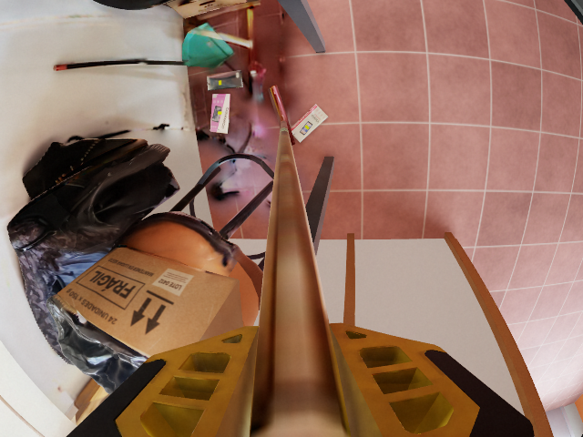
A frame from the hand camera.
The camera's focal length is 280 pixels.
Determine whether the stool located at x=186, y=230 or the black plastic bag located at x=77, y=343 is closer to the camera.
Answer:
black plastic bag
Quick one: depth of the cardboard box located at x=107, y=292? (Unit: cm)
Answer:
43.7
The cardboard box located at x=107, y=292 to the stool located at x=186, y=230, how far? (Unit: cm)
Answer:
23.7
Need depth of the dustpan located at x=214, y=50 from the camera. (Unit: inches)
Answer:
42.4
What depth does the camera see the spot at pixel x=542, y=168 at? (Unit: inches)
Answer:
40.1
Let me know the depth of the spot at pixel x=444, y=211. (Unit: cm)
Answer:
122.8
